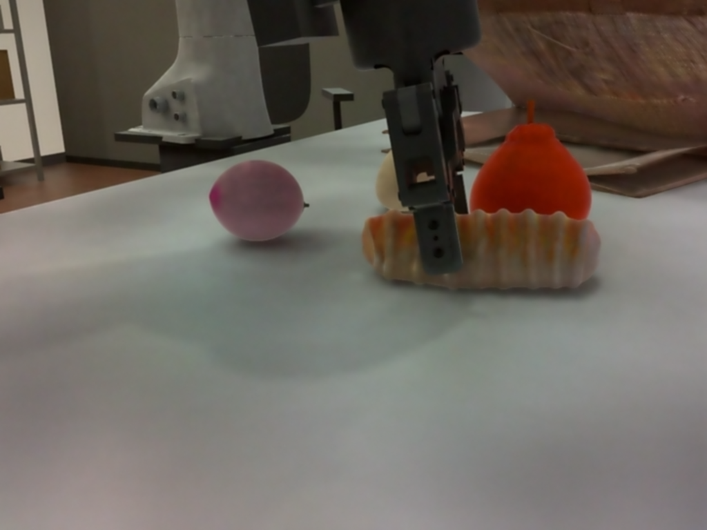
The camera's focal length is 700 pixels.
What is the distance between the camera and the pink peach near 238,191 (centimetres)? 47.9
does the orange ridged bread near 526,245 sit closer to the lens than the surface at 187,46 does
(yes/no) yes
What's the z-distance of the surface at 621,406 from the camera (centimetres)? 28.2
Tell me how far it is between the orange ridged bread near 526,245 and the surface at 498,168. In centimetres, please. 10.5
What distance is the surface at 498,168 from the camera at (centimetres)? 48.6
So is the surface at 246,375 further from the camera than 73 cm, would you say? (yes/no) no
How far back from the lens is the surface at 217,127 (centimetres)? 97.9
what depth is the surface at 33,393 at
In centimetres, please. 30.2
